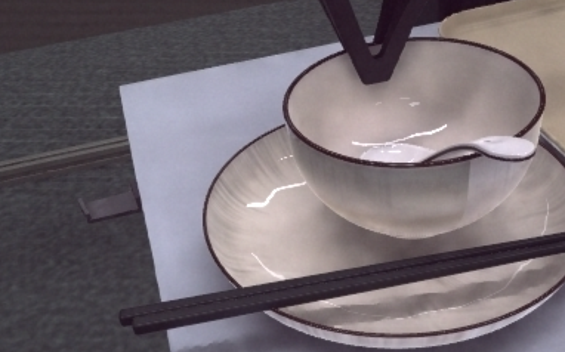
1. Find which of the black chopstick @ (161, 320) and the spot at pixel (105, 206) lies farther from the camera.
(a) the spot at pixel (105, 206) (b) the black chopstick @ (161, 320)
(a) the spot at pixel (105, 206)
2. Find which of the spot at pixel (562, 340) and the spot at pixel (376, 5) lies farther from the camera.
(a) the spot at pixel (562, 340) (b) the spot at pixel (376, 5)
(b) the spot at pixel (376, 5)
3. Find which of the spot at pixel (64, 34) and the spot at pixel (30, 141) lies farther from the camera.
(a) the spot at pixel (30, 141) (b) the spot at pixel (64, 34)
(b) the spot at pixel (64, 34)
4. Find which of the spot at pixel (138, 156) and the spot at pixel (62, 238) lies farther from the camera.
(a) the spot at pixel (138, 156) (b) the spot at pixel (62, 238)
(b) the spot at pixel (62, 238)
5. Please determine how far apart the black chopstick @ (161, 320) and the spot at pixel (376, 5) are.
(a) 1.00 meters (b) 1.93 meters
(b) 1.93 meters
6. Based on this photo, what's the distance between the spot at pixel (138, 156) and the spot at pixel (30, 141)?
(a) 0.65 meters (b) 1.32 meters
(b) 1.32 meters
